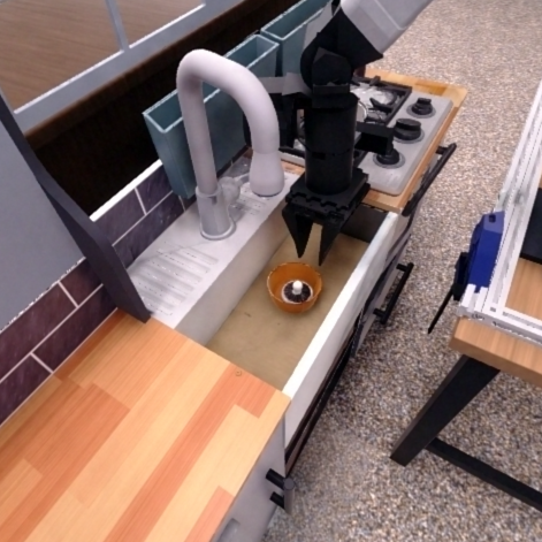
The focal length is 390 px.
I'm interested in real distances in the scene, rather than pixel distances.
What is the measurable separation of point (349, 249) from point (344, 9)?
1.225ft

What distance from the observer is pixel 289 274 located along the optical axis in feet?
2.00

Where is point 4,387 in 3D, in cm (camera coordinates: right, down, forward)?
(-26.3, 11.4, 37.7)

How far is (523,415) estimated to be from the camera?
905 mm

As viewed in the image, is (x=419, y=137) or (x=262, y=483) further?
(x=419, y=137)

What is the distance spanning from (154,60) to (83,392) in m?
0.48

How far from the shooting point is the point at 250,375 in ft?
1.38

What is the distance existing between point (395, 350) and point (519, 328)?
604 mm

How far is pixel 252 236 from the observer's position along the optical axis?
0.55 meters

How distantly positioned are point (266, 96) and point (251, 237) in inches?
9.47

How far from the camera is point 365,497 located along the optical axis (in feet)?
2.66

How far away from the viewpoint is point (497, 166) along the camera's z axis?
4.777ft

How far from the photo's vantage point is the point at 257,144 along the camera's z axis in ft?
1.16

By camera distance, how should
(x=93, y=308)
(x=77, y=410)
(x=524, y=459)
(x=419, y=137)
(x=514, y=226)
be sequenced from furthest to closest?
(x=524, y=459) → (x=419, y=137) → (x=514, y=226) → (x=93, y=308) → (x=77, y=410)

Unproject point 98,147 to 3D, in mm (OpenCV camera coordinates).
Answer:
(-258, -184, 577)

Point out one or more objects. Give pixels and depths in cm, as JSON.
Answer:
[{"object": "tap spout", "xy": [256, 107], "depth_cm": 33.2}, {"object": "orange cup", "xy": [282, 273], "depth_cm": 60.3}]

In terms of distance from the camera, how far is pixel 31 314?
0.37 m

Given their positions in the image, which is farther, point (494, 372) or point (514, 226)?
point (514, 226)
